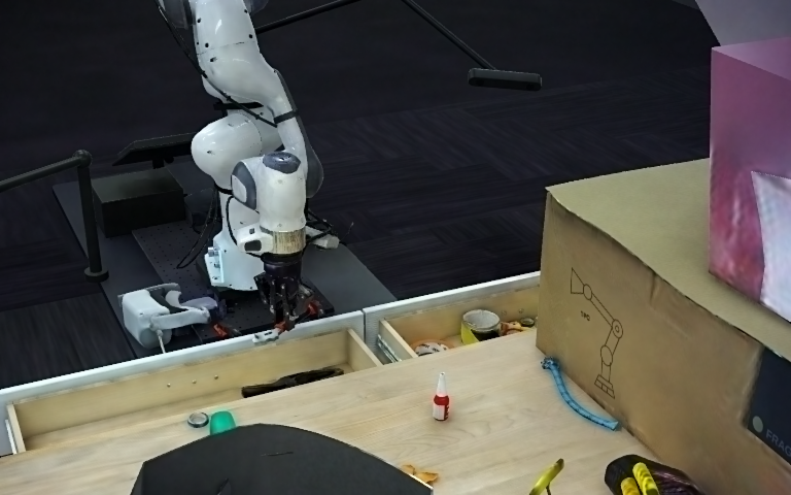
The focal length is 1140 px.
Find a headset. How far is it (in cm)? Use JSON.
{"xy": [160, 318], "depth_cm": 236.4}
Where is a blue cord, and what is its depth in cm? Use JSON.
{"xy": [548, 365], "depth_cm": 211.4}
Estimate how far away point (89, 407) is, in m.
2.212
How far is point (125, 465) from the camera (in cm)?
185.4
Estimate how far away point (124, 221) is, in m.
2.876
